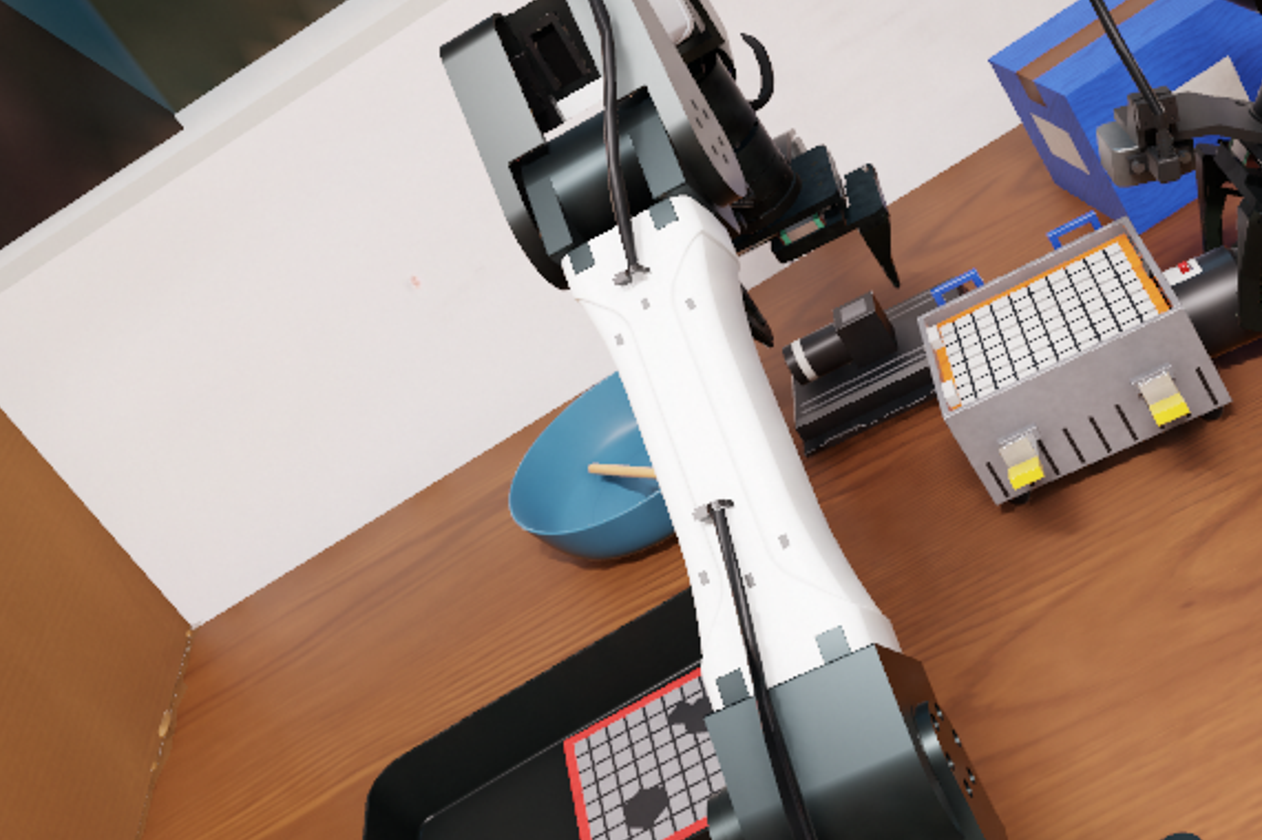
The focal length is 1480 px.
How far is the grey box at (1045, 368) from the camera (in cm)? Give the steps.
Real size ≈ 13.6 cm
Opposite edges: (944, 418), (1179, 302)
Size in the image = √((1179 − 944)² + (418 − 302)²) = 262 px
Distance = focal length × real size / size in the image = 1480 × 13.6 / 262 = 76.8 cm
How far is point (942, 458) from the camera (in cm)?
90.7
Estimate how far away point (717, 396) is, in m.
0.561
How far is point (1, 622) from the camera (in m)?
1.070
